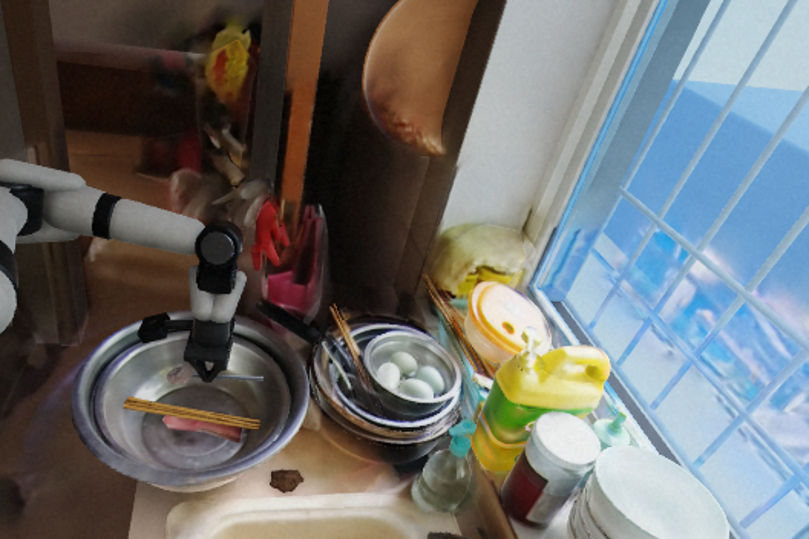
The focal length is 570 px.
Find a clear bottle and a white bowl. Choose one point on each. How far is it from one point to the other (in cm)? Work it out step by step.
Clear bottle: at (446, 484), depth ≈ 86.3 cm
White bowl: at (639, 503), depth ≈ 78.3 cm
Gap across the image ≈ 25.1 cm
Depth gap = 86.3 - 78.3 = 8.0 cm
Distance = sqrt(gap across the image^2 + depth gap^2) = sqrt(25.1^2 + 8.0^2) = 26.3 cm
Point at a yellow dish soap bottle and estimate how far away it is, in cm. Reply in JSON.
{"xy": [584, 385], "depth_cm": 80.3}
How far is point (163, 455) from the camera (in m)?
0.889
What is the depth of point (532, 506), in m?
0.806
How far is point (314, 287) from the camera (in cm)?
121.5
